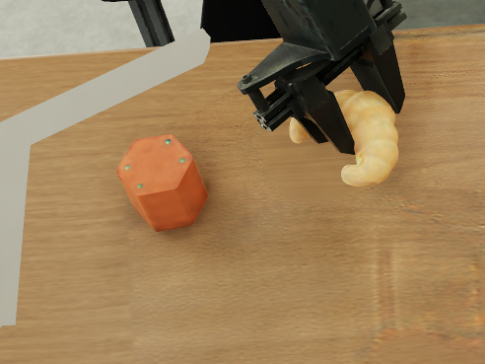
To fit around the hexagonal block near (144, 167), the fingers should spread 4.3 centimeters.
The hexagonal block near (144, 167) is at a depth of 58.4 centimeters.
